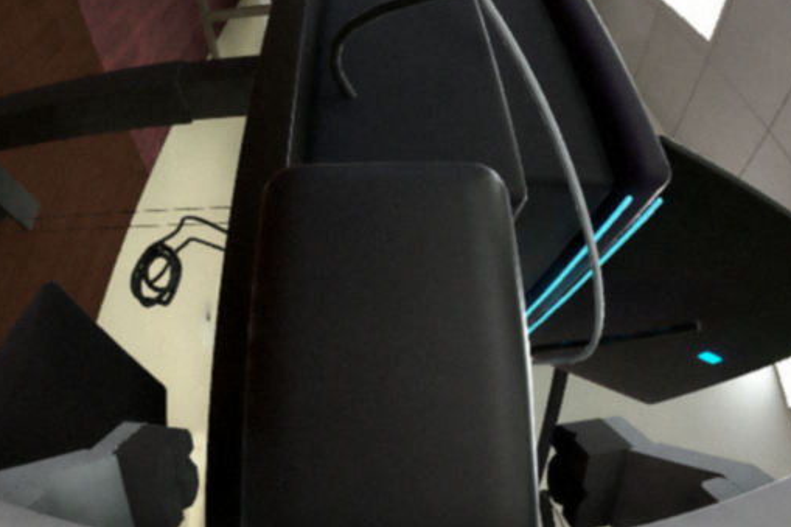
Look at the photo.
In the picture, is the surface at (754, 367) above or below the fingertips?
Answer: Above.
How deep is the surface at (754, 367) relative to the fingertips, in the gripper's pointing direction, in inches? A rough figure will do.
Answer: 8 inches.
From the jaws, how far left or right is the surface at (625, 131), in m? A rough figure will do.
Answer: 0.12 meters right.
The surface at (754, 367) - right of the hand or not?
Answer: Yes.
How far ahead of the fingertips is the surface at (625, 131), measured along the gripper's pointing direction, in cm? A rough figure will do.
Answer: 11 centimeters.
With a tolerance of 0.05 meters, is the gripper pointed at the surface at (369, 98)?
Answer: No.
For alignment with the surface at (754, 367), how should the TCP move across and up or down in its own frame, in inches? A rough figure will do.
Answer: 14 inches right / 3 inches down.
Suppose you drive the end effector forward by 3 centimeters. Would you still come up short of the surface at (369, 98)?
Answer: Yes.
